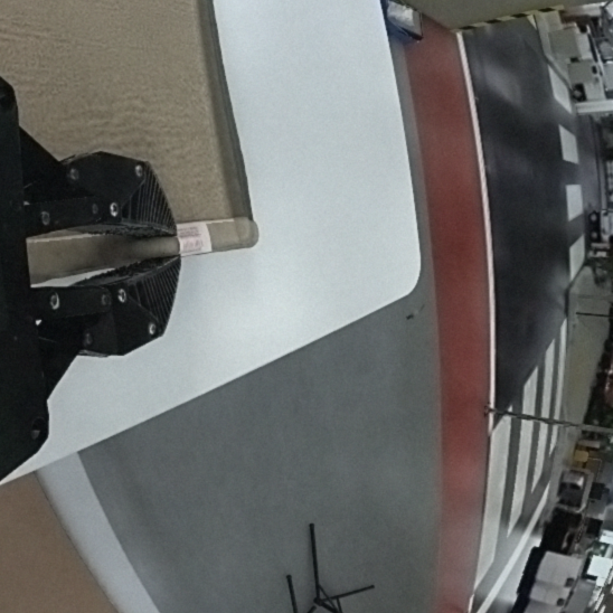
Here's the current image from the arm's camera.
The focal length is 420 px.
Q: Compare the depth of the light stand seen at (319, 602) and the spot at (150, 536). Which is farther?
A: the light stand seen at (319, 602)
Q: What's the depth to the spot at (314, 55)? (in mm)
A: 337 millimetres
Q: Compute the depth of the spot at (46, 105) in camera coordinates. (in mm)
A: 171 millimetres
